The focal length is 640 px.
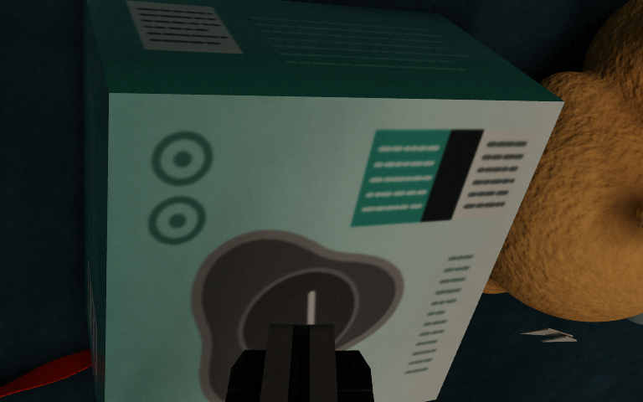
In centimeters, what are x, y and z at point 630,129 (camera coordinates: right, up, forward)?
(14.0, 3.2, 29.0)

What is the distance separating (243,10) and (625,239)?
0.189 metres

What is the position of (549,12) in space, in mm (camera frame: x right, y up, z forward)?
(118, 98, 330)

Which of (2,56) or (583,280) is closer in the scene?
(2,56)

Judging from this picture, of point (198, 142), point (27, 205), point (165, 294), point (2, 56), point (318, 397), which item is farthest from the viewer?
point (27, 205)

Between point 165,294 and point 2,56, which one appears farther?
point 2,56

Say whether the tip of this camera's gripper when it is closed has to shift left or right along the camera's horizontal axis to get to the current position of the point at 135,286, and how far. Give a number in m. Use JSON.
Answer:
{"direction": "left", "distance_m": 0.058}

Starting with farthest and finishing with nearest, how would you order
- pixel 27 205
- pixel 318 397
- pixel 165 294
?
pixel 27 205 > pixel 165 294 > pixel 318 397

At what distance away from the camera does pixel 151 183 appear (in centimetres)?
19.3

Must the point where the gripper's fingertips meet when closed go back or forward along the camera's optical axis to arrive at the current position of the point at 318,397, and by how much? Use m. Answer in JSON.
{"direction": "back", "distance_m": 0.018}

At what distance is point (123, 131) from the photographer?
180mm

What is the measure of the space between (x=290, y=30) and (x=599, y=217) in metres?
0.154

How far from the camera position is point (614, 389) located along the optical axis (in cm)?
62.1

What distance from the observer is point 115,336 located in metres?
0.222

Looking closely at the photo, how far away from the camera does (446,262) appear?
0.265m

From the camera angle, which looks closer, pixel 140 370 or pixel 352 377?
pixel 352 377

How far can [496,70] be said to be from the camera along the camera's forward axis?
250 mm

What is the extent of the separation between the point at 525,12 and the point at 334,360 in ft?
0.849

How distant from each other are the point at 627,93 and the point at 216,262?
203mm

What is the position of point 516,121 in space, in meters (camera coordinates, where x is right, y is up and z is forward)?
(0.071, 0.029, 0.233)

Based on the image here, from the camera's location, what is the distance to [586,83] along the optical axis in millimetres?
303

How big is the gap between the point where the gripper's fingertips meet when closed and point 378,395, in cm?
18.1

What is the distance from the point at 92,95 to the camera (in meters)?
0.224

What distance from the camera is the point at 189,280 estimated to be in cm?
22.0

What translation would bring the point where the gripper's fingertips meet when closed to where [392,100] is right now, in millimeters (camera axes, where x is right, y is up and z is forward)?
(27, 70, 73)

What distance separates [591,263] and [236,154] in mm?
174

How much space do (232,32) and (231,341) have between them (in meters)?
0.115
